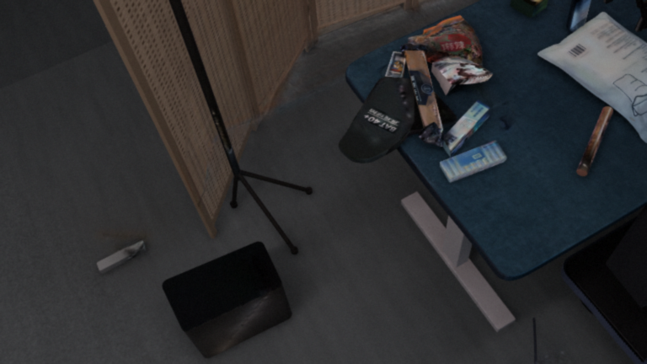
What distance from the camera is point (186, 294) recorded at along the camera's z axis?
186.8 centimetres

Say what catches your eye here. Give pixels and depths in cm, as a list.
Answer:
- colourful snack bag (449, 44): 159.5 cm
- black case (211, 308): 183.7 cm
- dark racket case (397, 123): 150.9 cm
- elongated grey block (120, 258): 221.4 cm
- flat rectangular box (482, 153): 145.0 cm
- white plastic package (613, 49): 155.0 cm

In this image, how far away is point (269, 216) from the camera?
2.155 metres

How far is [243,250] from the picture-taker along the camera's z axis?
193.1 cm

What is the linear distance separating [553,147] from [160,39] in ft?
3.327

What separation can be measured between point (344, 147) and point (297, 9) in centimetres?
117.3

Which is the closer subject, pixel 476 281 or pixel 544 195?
pixel 544 195

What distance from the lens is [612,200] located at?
137.3cm

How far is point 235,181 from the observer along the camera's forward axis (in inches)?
85.16

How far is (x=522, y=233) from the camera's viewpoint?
53.07 inches

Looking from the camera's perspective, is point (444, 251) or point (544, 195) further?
point (444, 251)

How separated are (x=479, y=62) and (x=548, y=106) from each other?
20.2cm

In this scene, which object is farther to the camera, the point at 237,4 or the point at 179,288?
the point at 237,4

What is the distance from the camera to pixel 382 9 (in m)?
2.744

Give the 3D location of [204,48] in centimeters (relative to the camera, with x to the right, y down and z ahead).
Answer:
(-36.0, -40.4, 190.1)

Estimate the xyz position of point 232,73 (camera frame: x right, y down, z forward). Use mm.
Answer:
(-313, -371, 2157)

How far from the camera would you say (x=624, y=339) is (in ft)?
5.892

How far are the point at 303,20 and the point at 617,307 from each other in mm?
1569
